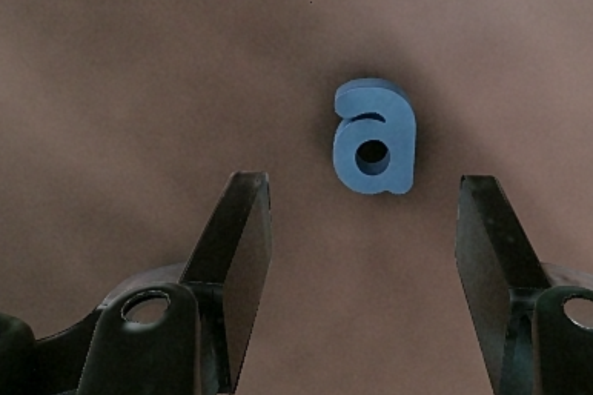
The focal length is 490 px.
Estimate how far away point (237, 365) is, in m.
0.082
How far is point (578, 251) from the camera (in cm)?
16.5
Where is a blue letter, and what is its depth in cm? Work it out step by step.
Pixel: (372, 97)
Opposite edges: (374, 78), (374, 193)
Apparent size = 193 - 78 = 115 px
Physical size ≈ 3.4 cm
Distance from the camera = focal length · physical size / apparent size = 490 · 3.4 / 115 = 14.5 cm
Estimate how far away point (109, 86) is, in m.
0.142
